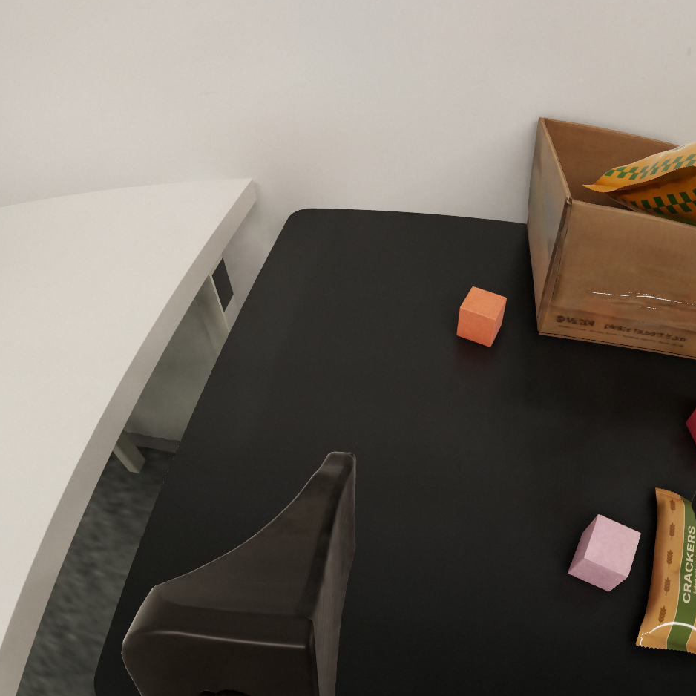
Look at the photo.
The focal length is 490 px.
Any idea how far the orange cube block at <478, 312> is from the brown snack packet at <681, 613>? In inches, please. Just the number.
11.6
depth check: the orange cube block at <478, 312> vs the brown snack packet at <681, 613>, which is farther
orange cube block
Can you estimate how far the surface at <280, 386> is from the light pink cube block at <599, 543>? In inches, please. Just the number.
11.3
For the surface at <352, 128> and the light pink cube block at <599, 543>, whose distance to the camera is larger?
surface at <352, 128>
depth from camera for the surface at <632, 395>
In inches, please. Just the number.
15.2
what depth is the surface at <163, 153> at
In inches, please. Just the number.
23.7
